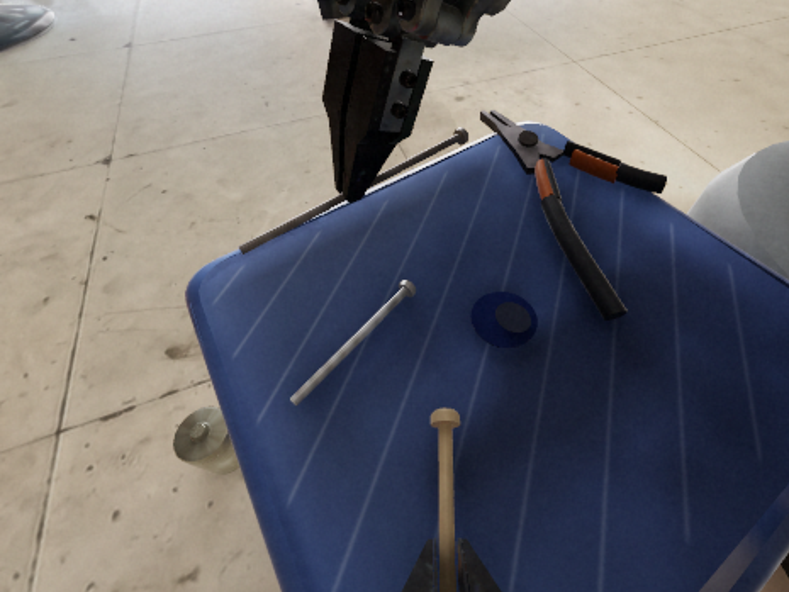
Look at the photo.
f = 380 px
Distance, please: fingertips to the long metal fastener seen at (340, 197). around 0.120 m
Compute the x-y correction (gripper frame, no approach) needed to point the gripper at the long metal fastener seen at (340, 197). 0.041 m left / 0.098 m up
